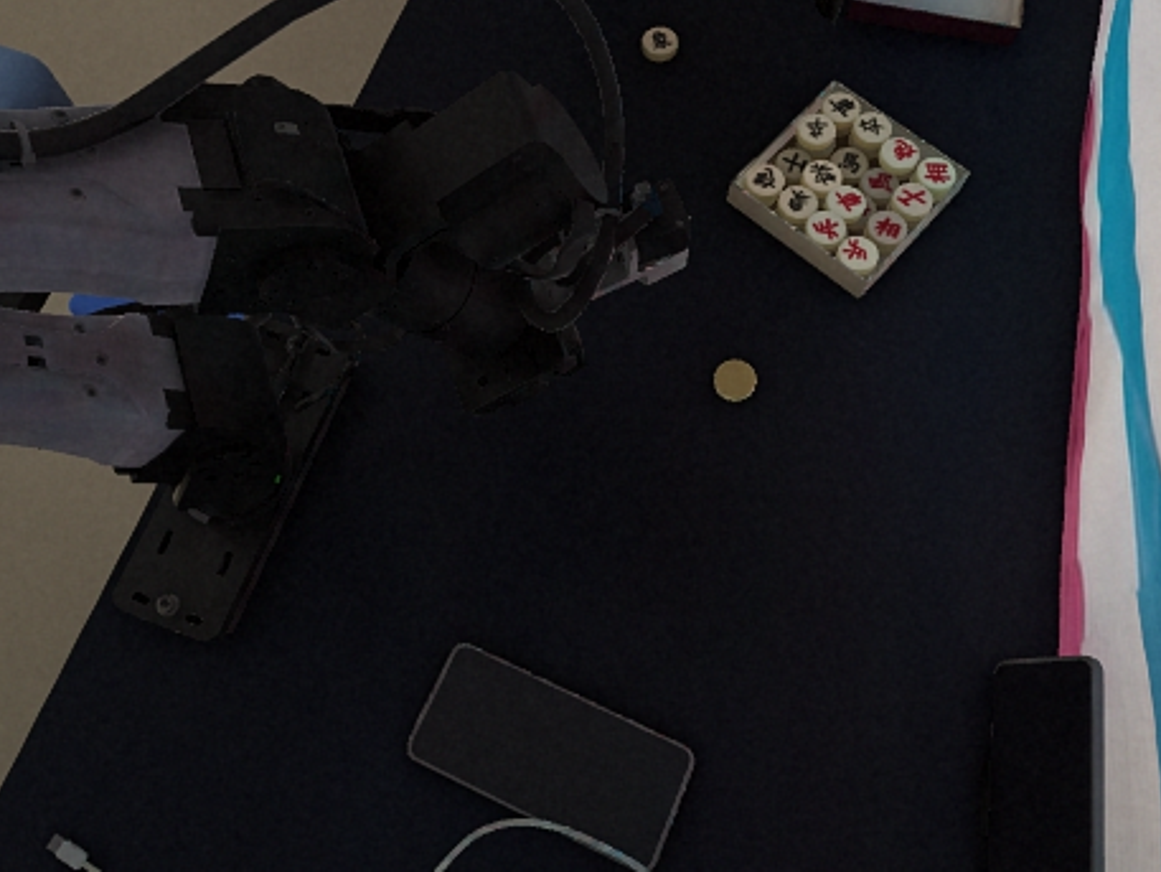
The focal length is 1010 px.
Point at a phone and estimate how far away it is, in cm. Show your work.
Location: (577, 774)
Opposite edges: (429, 697), (675, 813)
Size in pixels = sqrt((675 - 429)^2 + (813 - 697)^2) = 272 px
Physical size: about 15.3 cm
Depth = focal length * physical size / size in pixels = 1010 * 15.3 / 272 = 56.8 cm
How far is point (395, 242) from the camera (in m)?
0.407
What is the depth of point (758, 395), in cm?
65.8
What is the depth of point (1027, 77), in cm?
74.4
